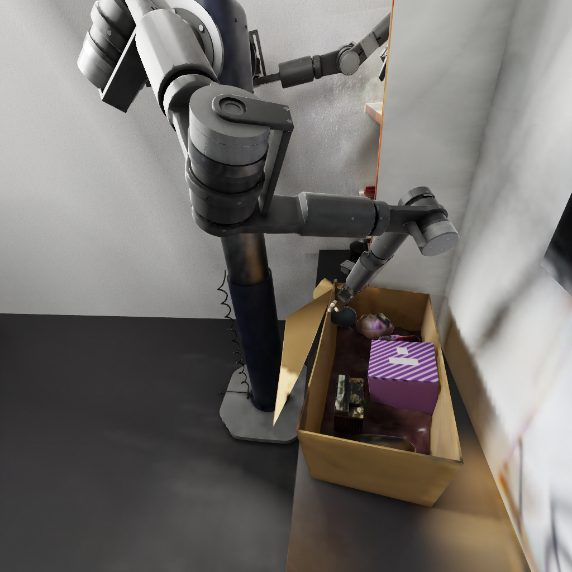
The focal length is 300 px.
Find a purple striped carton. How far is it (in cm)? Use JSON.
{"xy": [395, 365], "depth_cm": 75.9}
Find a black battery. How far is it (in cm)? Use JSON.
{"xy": [354, 392], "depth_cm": 75.8}
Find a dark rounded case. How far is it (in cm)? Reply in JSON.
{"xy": [344, 319], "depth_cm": 95.7}
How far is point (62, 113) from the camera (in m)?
1.564
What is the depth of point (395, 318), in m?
1.059
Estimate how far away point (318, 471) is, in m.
0.708
